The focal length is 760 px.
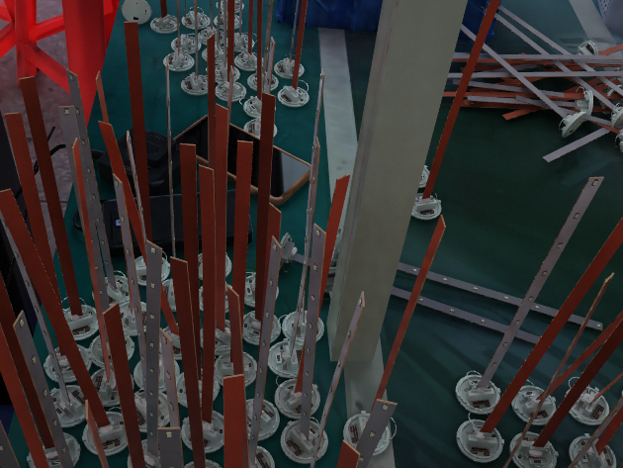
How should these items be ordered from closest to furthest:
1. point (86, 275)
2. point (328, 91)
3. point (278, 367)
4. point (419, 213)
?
point (278, 367), point (86, 275), point (419, 213), point (328, 91)

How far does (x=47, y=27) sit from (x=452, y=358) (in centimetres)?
173.9

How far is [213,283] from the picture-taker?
0.554 m

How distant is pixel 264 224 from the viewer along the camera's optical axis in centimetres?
63.3

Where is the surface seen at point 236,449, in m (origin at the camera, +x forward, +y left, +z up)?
(0.428, 0.042, -0.121)

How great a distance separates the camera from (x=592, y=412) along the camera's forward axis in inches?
28.21

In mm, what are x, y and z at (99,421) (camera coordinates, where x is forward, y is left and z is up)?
(645, 180, -160)

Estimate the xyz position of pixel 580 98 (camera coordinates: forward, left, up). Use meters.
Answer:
(1.019, -0.362, 0.182)

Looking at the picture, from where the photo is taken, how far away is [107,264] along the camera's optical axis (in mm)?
728

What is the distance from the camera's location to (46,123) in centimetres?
205.5

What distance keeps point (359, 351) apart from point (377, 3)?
591mm

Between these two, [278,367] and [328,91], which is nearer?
[278,367]

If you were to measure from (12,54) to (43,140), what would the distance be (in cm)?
187.6

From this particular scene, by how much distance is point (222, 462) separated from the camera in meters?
0.655

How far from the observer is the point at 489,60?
1082mm

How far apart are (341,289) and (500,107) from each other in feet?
1.570

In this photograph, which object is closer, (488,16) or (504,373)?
(488,16)

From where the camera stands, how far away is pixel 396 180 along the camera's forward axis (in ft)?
1.849

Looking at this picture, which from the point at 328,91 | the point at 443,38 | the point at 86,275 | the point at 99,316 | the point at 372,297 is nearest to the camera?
the point at 443,38

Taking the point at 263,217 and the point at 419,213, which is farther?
the point at 419,213

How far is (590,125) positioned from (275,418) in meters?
0.623

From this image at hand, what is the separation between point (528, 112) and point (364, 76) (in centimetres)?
22.9

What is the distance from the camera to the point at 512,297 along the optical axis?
798mm
